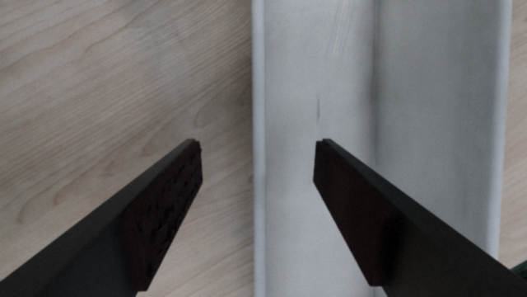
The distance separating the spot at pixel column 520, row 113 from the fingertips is ten inches.
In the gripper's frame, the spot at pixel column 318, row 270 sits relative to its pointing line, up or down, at four inches down.
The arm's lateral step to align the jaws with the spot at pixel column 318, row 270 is two inches to the right.
